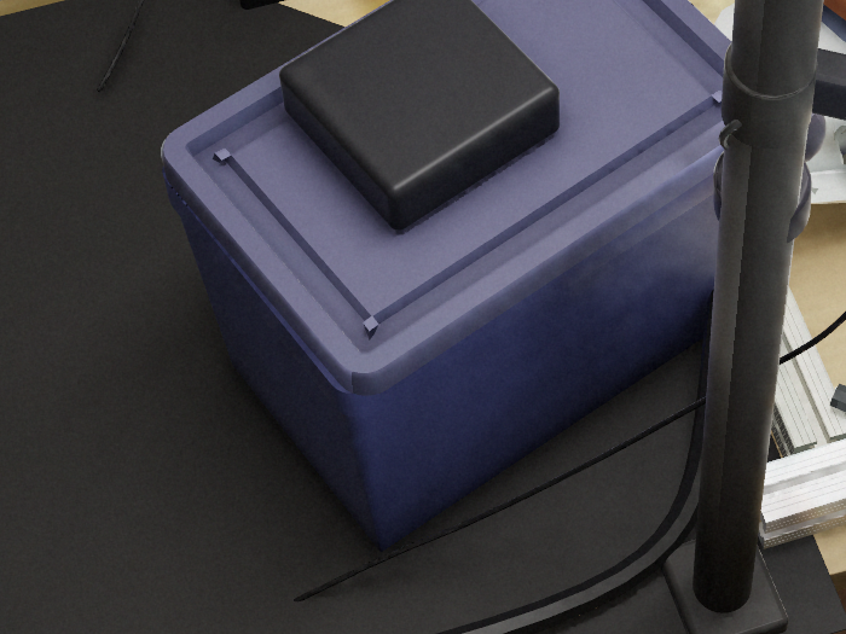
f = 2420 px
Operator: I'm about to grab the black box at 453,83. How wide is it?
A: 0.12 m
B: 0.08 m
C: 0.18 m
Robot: A
